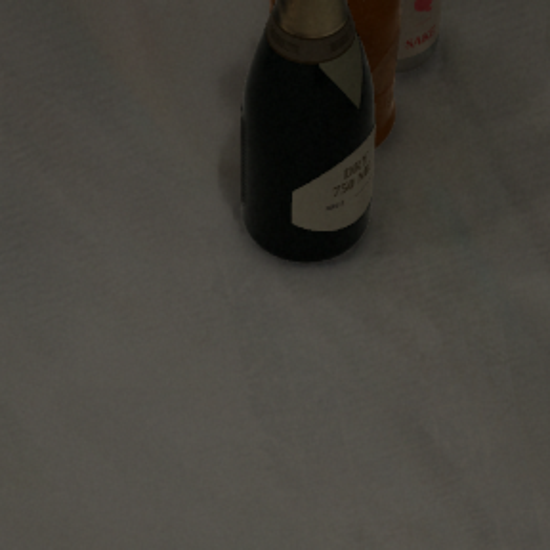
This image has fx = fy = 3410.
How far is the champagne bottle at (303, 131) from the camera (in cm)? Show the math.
Real span: about 8.8 cm
Endpoints: (241, 131), (375, 131)
Span in the image = 375 - 241 = 134 px
Depth = focal length * real span / span in the image = 3410 * 8.8 / 134 = 223.9 cm
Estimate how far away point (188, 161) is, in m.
2.35
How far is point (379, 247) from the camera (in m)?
2.31
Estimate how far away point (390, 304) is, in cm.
227.9
